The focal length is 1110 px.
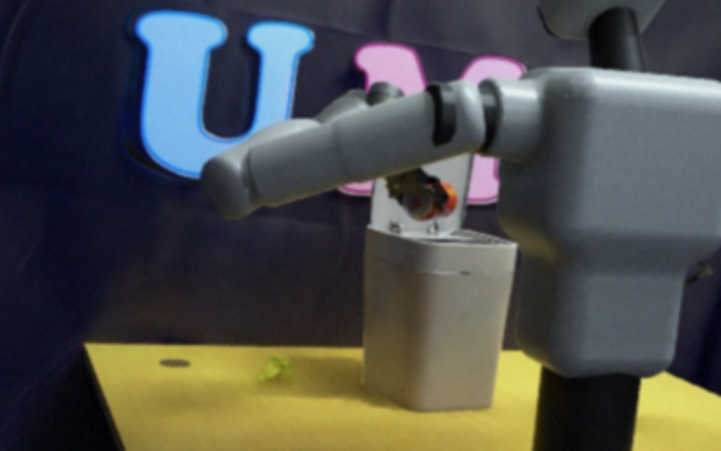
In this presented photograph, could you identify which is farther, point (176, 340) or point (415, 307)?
point (176, 340)

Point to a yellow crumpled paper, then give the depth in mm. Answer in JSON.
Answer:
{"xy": [276, 364], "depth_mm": 2000}

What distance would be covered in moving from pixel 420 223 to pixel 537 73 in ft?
2.254

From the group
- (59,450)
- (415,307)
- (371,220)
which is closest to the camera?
(415,307)

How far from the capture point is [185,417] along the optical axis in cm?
173.8

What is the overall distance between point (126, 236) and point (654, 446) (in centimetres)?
101.9

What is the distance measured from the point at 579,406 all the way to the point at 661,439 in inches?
20.73

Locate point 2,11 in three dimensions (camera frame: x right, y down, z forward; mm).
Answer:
(-603, -360, 1857)

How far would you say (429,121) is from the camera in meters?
1.340

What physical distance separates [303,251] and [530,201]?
89.1 cm

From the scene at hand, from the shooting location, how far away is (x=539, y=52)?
2269mm

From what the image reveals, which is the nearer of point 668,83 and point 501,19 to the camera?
point 668,83

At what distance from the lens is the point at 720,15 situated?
2486mm

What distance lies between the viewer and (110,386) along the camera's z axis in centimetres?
187.2

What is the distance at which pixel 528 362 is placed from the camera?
7.753ft

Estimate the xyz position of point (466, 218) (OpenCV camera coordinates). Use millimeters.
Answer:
(218, -15, 2291)

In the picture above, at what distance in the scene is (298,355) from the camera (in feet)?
7.313

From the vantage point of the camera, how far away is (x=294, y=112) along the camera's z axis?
2119 millimetres
